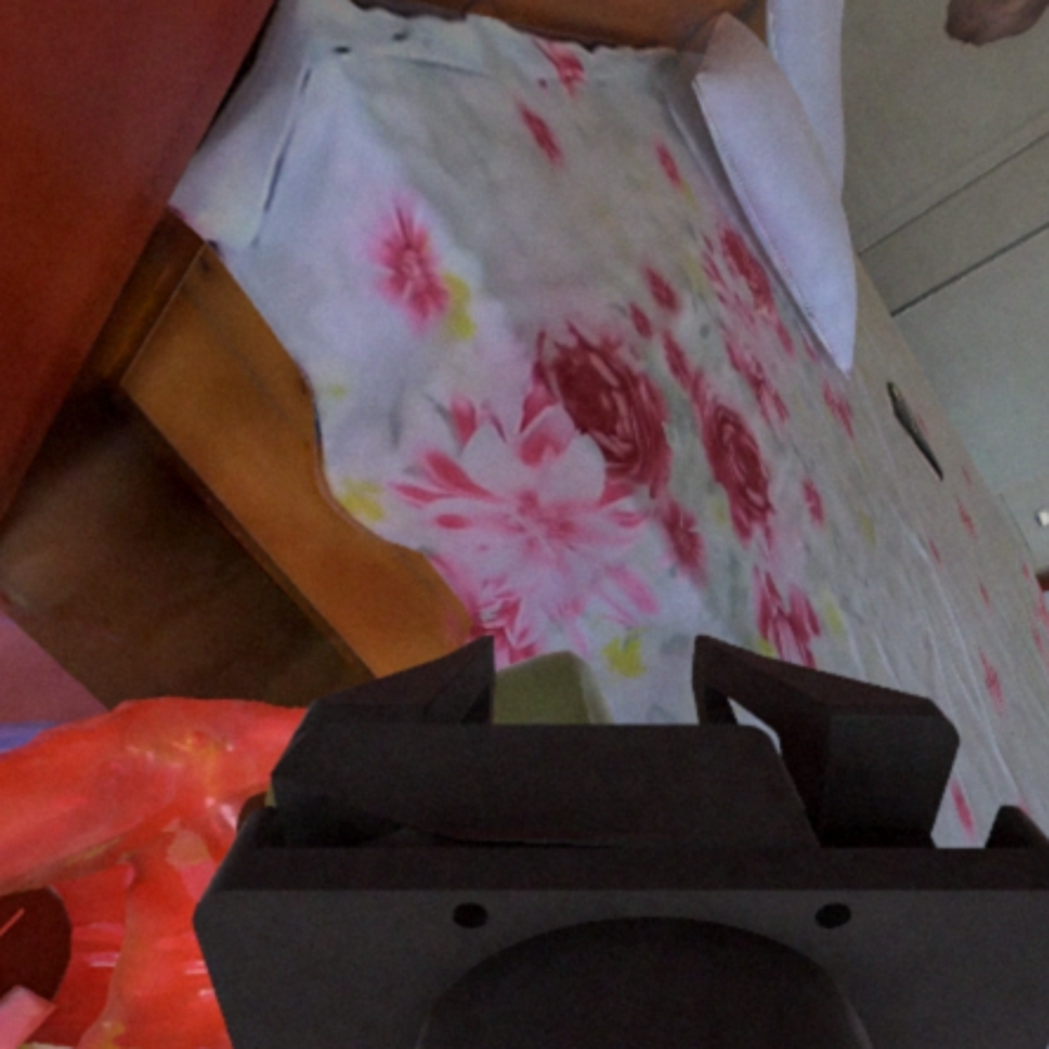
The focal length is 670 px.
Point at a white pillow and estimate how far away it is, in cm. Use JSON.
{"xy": [740, 114], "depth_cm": 83.3}
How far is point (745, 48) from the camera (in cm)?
93.9
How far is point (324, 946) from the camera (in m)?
0.076
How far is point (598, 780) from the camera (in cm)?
8.9
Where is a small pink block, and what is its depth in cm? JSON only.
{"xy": [5, 1021], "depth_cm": 45.7}
